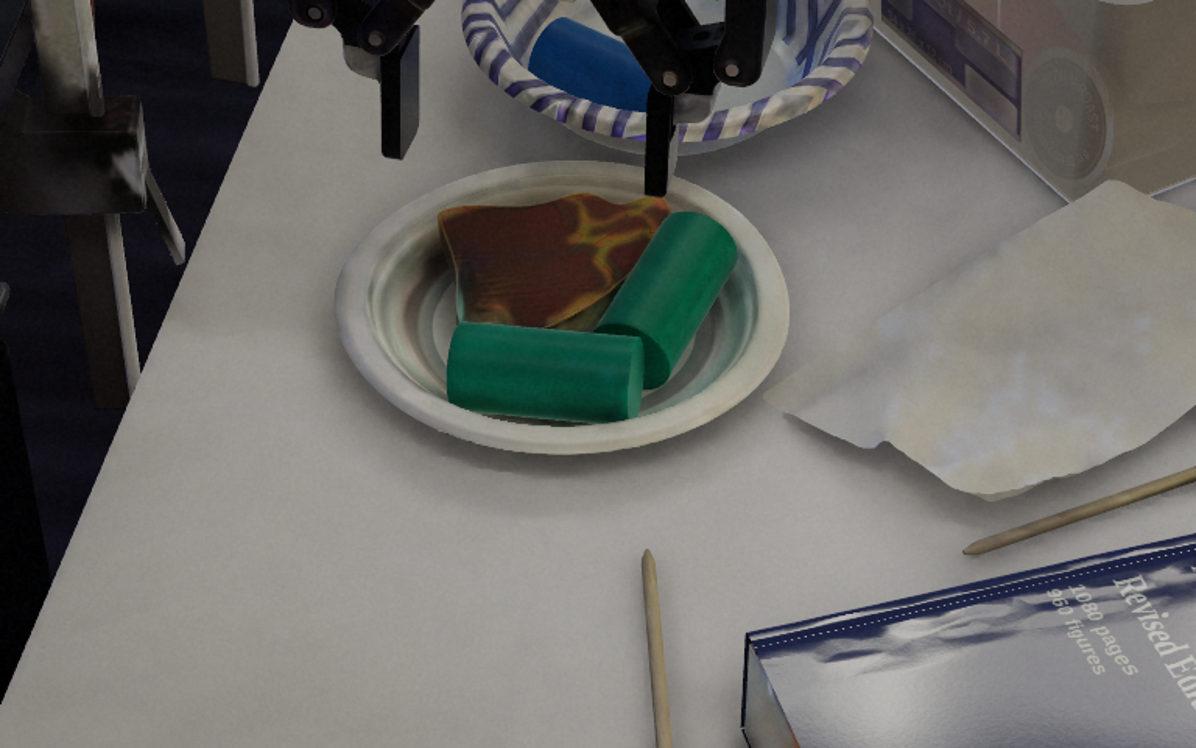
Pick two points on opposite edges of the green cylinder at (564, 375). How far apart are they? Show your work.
Actual size ~ 6.4 cm
Opposite edges: (447, 365), (643, 382)
Apparent size = sqrt((643 - 447)**2 + (382 - 365)**2) = 197 px
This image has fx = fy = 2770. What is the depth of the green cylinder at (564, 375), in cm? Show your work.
Distance from the camera = focal length * actual size / apparent size = 2770 * 6.4 / 197 = 90.0 cm
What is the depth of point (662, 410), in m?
0.892
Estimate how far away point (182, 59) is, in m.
2.334
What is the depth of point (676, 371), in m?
0.927
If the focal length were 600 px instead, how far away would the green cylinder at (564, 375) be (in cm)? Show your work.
Distance from the camera = focal length * actual size / apparent size = 600 * 6.4 / 197 = 19.5 cm
